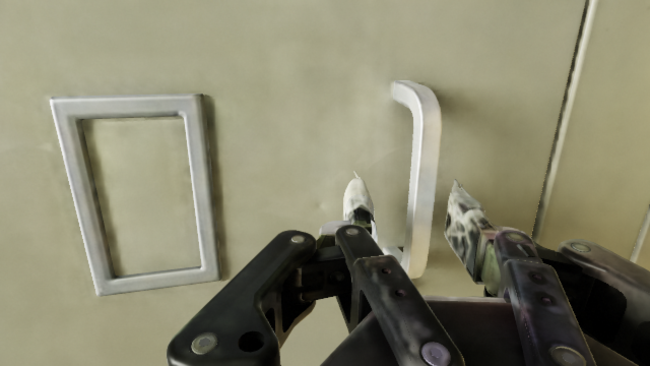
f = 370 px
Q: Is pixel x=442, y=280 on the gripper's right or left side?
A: right
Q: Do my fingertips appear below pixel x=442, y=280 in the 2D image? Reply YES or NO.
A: NO
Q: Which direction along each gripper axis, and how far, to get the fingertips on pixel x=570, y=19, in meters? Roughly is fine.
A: right by 0.08 / up by 0.08 / forward by 0.03
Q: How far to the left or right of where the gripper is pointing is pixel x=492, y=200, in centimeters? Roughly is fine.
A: right by 5
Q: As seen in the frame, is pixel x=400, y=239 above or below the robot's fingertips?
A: below
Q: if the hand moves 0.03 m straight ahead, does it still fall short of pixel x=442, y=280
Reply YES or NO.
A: NO
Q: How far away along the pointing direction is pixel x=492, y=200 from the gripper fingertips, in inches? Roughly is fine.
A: 1
